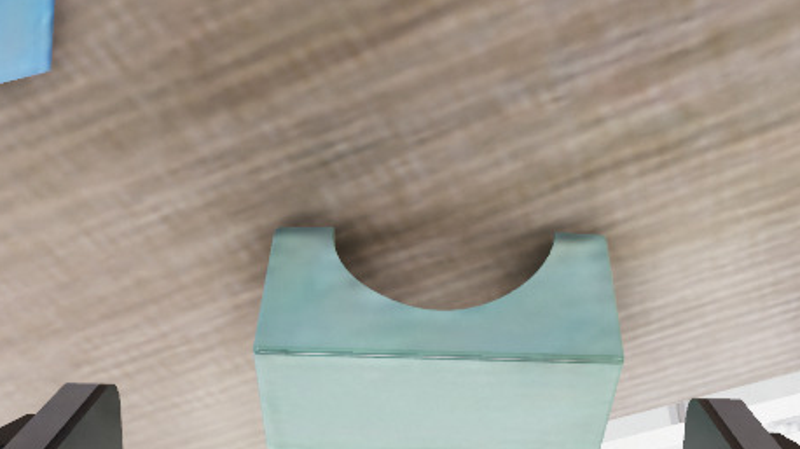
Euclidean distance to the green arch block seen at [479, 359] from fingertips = 0.7 inches
